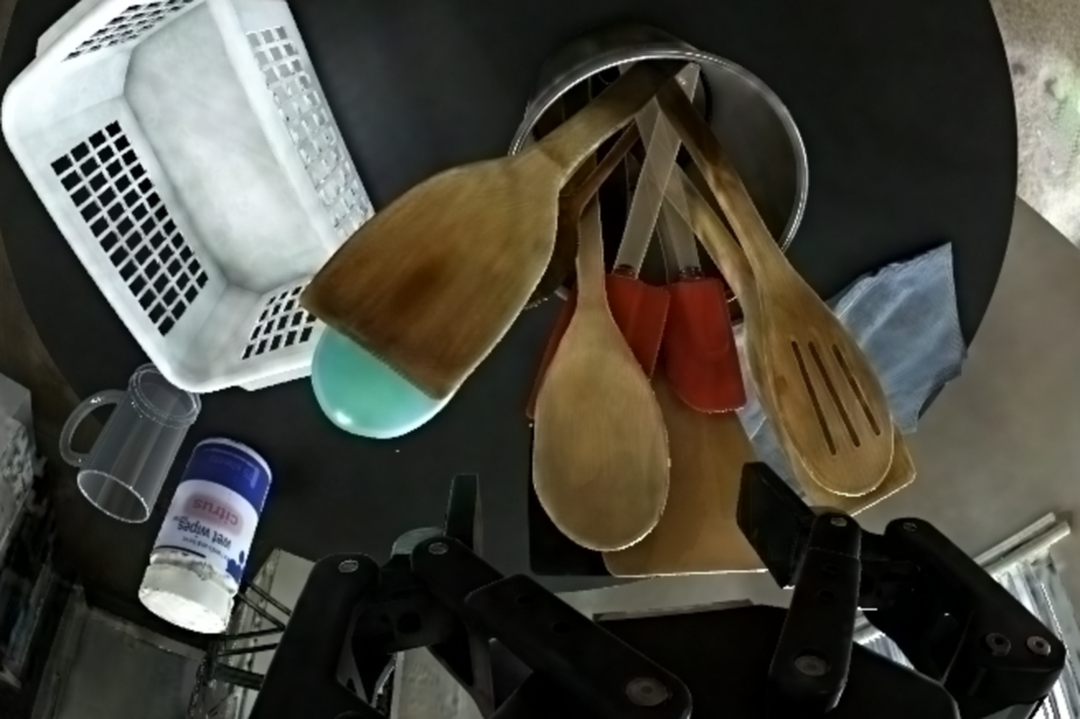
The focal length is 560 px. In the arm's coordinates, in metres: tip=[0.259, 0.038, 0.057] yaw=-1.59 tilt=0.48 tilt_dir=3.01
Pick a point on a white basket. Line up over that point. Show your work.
White basket: at (238, 152)
Going straight down, the gripper lands at: (583, 242)
Gap right in the image ≈ -0.254 m
Gap up in the image ≈ 0.012 m
Image right, in the arm's axes = (cos(yaw), sin(yaw)) = (cos(-1.59), sin(-1.59)) = (-0.019, -1.000)
Image up, in the arm's axes = (-sin(yaw), cos(yaw)) = (1.000, -0.019)
Move = gap right × image right + gap up × image up = -0.254 × (-0.019, -1.000) + 0.012 × (1.000, -0.019) = (0.017, 0.254) m
New position = tip + move = (0.259, 0.038) + (0.017, 0.254) = (0.276, 0.292) m
Distance to move = √(0.017² + 0.254²) = 0.255 m
Already lined up (within 0.02 m)? 0.255 ≥ 0.02, so no
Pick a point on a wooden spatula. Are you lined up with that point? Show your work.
Wooden spatula: at (441, 251)
Going straight down, the gripper lands at: (583, 242)
Gap right in the image ≈ -0.055 m
Gap up in the image ≈ 0.044 m
Image right, in the arm's axes = (cos(yaw), sin(yaw)) = (cos(-1.59), sin(-1.59)) = (-0.019, -1.000)
Image up, in the arm's axes = (-sin(yaw), cos(yaw)) = (1.000, -0.019)
Move = gap right × image right + gap up × image up = -0.055 × (-0.019, -1.000) + 0.044 × (1.000, -0.019) = (0.045, 0.054) m
New position = tip + move = (0.259, 0.038) + (0.045, 0.054) = (0.304, 0.092) m
Distance to move = √(0.045² + 0.054²) = 0.070 m
Lined up (within 0.02 m)? 0.070 ≥ 0.02, so no
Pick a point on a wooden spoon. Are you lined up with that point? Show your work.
Wooden spoon: at (617, 434)
Going straight down, the gripper lands at: (583, 242)
Gap right in the image ≈ 0.013 m
Gap up in the image ≈ -0.045 m
Image right, in the arm's axes = (cos(yaw), sin(yaw)) = (cos(-1.59), sin(-1.59)) = (-0.019, -1.000)
Image up, in the arm's axes = (-sin(yaw), cos(yaw)) = (1.000, -0.019)
Move = gap right × image right + gap up × image up = 0.013 × (-0.019, -1.000) + (-0.045) × (1.000, -0.019) = (-0.045, -0.012) m
New position = tip + move = (0.259, 0.038) + (-0.045, -0.012) = (0.214, 0.026) m
Distance to move = √((-0.045)² + (-0.012)²) = 0.047 m
Lined up (within 0.02 m)? 0.047 ≥ 0.02, so no
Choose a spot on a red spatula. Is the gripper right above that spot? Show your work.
Red spatula: at (642, 317)
Going straight down, the gripper lands at: (583, 242)
Gap right in the image ≈ 0.027 m
Gap up in the image ≈ -0.019 m
Image right, in the arm's axes = (cos(yaw), sin(yaw)) = (cos(-1.59), sin(-1.59)) = (-0.019, -1.000)
Image up, in the arm's axes = (-sin(yaw), cos(yaw)) = (1.000, -0.019)
Move = gap right × image right + gap up × image up = 0.027 × (-0.019, -1.000) + (-0.019) × (1.000, -0.019) = (-0.020, -0.027) m
New position = tip + move = (0.259, 0.038) + (-0.020, -0.027) = (0.239, 0.011) m
Distance to move = √((-0.020)² + (-0.027)²) = 0.034 m
Lined up (within 0.02 m)? 0.034 ≥ 0.02, so no
